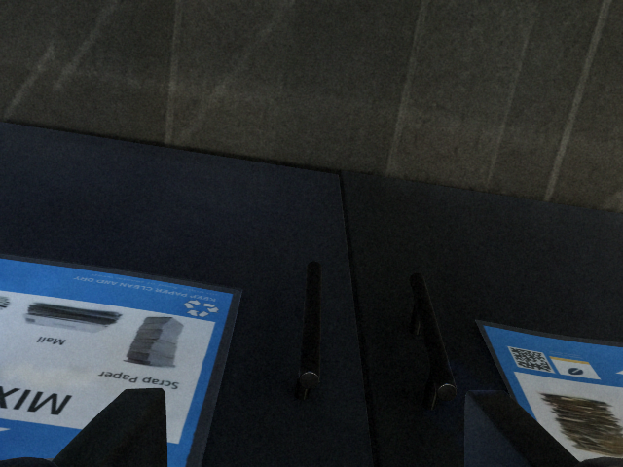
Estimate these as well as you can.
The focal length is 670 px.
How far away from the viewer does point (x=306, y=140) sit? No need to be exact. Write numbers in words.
ninety-two centimetres
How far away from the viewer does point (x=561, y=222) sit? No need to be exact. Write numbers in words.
eighty-four centimetres
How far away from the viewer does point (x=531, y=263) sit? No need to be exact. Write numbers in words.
sixty-nine centimetres
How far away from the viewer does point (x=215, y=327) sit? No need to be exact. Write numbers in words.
forty-six centimetres
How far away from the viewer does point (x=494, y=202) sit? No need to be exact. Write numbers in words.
eighty-eight centimetres
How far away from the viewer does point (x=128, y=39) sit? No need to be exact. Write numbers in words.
eighty-seven centimetres
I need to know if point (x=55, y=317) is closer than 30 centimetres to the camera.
no
